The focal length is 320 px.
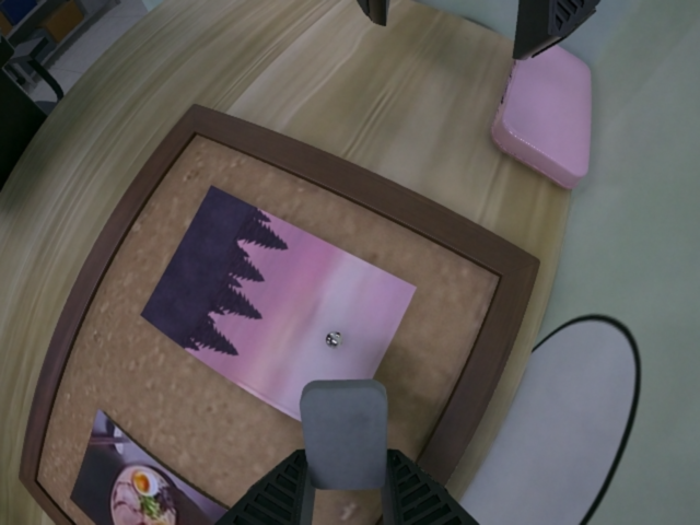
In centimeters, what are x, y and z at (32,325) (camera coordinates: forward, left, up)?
(18.7, 29.7, -5.9)

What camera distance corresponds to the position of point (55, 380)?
0.159m

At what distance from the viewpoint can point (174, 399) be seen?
166mm

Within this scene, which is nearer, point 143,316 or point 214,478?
point 214,478

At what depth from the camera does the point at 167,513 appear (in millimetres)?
141

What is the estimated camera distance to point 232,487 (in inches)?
6.00

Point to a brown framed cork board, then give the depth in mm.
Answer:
[349,212], 200 mm

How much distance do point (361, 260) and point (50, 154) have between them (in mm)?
377

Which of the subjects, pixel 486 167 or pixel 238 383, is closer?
pixel 238 383

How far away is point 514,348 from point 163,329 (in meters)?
0.232

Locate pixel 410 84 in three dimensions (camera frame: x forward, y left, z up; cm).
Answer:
(25.1, -5.4, 15.9)

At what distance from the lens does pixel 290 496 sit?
0.073 meters

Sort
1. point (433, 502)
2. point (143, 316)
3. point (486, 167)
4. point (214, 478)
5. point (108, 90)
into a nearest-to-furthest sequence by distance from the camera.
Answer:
point (433, 502), point (214, 478), point (143, 316), point (486, 167), point (108, 90)

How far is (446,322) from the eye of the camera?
0.182 m

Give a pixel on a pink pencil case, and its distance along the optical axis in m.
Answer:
(548, 115), 0.219 m

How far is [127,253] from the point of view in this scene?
0.191 meters

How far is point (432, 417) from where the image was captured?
6.57 inches

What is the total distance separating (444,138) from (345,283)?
5.74 inches

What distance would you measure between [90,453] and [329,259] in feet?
0.766

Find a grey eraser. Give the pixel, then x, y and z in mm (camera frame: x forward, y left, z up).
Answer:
[358,459], at (84, -2, -60)
